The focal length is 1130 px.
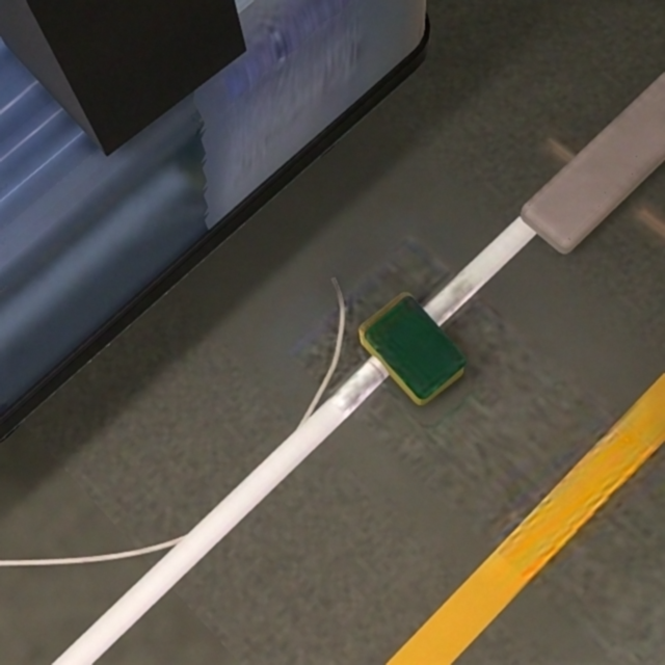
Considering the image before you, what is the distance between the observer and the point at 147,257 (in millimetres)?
1028

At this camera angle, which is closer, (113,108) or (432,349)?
(113,108)

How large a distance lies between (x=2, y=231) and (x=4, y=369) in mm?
156

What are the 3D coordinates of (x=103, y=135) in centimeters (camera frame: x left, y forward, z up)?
(17.2, 85.1, 14.8)

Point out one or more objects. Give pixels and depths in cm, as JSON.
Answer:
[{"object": "sponge", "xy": [393, 333], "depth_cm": 117.9}]

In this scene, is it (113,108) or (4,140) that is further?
(4,140)

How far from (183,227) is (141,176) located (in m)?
0.119

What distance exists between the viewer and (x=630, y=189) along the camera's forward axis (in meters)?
1.228

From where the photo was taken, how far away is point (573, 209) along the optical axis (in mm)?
1217

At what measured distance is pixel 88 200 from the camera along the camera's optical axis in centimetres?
90.2

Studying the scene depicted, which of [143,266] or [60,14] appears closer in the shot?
[60,14]

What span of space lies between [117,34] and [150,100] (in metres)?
0.087

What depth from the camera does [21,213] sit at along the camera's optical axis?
0.877 meters

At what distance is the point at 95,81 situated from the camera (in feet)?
2.614

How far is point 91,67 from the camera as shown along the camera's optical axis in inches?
30.81

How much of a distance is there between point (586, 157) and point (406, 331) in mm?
283

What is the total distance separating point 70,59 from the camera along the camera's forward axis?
0.761 metres

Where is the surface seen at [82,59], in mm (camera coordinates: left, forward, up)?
(170, 770, 185)
